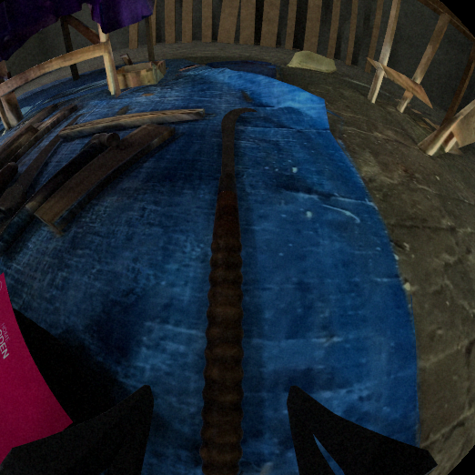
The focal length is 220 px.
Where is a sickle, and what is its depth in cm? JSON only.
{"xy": [227, 370], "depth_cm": 15.4}
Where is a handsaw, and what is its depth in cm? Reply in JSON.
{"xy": [5, 208], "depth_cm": 27.0}
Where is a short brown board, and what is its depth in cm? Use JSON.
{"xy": [117, 157], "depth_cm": 33.7}
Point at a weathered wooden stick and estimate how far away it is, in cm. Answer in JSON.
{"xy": [154, 117], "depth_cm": 42.1}
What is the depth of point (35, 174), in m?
0.338
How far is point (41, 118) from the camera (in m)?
0.555
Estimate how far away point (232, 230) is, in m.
0.234
